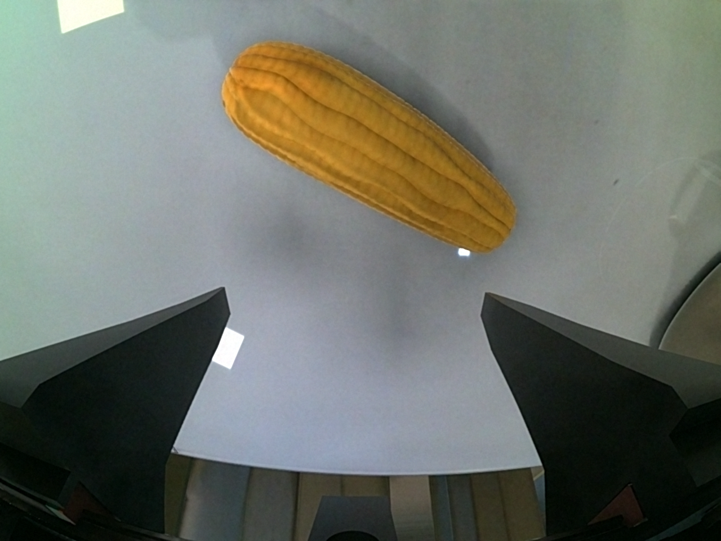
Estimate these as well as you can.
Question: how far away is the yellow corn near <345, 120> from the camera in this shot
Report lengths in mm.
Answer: 140

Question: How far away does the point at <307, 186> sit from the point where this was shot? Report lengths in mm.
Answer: 215

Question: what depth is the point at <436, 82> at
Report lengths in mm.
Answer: 175

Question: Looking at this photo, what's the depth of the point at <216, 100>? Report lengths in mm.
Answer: 178

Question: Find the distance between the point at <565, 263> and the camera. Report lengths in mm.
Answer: 253

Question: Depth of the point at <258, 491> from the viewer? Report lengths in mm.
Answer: 853

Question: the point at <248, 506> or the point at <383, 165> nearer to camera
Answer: point at <383, 165>

